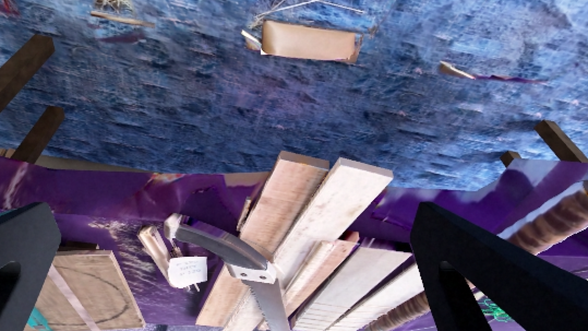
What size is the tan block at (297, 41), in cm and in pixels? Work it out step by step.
True size ≈ 24.8 cm
Edges: (261, 36), (359, 50)
Size in the image = √((359 − 261)² + (50 − 36)²) = 99 px
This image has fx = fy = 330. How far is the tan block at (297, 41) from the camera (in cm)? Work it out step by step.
Depth = focal length × true size ÷ size in the image = 330 × 24.8 ÷ 99 = 82.7 cm
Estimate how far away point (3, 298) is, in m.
0.074
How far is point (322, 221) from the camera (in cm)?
36.3
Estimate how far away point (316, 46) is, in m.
0.803
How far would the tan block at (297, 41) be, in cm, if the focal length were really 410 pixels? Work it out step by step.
Depth = focal length × true size ÷ size in the image = 410 × 24.8 ÷ 99 = 102.7 cm
